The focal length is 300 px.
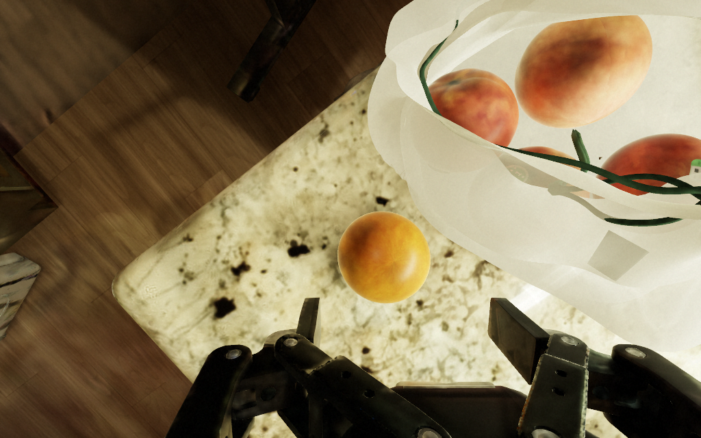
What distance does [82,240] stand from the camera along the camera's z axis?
1.15 metres

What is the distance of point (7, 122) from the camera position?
108.2 centimetres

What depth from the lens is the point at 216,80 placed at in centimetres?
107.4

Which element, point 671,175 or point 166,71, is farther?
point 166,71

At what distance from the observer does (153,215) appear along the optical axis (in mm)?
1141

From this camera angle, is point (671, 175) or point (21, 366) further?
point (21, 366)

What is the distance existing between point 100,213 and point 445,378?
136.7cm

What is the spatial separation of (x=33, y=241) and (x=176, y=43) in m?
0.94

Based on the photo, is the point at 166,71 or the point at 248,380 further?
the point at 166,71

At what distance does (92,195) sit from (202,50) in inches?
26.81

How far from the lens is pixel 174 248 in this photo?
23.6 cm

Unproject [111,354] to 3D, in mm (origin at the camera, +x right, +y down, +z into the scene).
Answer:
(-979, 553, 1221)

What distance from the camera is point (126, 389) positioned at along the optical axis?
4.087 feet

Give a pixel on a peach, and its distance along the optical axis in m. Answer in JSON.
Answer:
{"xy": [554, 74], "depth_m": 0.171}

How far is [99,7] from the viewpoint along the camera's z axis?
1.03 metres

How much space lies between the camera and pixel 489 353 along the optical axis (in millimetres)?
254

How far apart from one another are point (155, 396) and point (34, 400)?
0.50 m

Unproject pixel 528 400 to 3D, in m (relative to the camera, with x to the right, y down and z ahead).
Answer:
(0.045, 0.046, 0.075)
